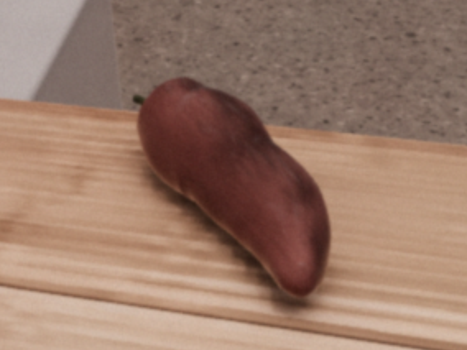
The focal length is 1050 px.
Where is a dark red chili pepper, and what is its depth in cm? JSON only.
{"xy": [216, 158], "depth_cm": 41.1}
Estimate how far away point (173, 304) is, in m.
0.390
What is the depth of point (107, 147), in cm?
48.8
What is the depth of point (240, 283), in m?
0.399
